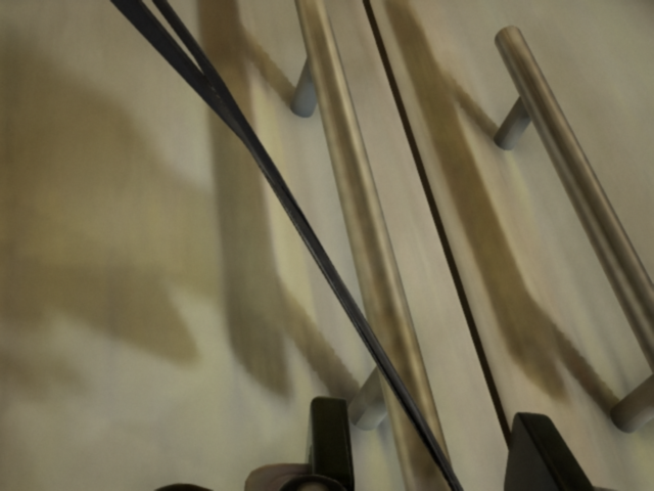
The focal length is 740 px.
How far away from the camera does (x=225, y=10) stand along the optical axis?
31.3 centimetres

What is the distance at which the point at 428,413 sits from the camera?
17.3 cm

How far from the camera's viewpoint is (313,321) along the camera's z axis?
221mm

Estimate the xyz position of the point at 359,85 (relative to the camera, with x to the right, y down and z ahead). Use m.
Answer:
(0.013, -0.066, 0.309)

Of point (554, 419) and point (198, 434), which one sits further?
point (554, 419)

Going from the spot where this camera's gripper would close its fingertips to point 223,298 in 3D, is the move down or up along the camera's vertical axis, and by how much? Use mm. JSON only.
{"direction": "up", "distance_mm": 29}

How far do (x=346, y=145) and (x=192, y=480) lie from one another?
0.107 metres

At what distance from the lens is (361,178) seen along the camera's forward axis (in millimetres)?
220

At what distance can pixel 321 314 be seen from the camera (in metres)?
0.224

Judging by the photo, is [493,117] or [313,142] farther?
[493,117]

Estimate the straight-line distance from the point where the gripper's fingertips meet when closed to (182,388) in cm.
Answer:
6.6

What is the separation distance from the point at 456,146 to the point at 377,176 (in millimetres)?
48

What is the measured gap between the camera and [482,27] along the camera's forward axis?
0.378 metres

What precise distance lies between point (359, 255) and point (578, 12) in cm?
29.2

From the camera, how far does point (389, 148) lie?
287mm

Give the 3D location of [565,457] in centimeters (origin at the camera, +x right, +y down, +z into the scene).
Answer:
(4.5, 4.0, 14.2)

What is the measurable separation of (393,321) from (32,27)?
17.6 cm

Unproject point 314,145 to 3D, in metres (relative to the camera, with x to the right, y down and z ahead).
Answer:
(-0.005, -0.037, 0.274)

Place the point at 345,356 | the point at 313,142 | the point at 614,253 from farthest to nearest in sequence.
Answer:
the point at 313,142, the point at 614,253, the point at 345,356

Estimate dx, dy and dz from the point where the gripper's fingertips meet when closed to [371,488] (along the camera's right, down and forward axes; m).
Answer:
(-0.010, 0.019, 0.027)

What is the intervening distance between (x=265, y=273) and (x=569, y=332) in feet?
0.356

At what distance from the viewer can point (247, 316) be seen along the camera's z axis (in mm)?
215

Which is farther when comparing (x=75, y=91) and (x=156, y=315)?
(x=75, y=91)

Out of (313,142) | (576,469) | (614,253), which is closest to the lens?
(576,469)

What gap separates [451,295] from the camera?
0.247 metres

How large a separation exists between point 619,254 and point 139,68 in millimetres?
179

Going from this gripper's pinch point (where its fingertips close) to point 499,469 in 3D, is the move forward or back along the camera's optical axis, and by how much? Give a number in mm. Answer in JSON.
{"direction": "forward", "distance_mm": 43}
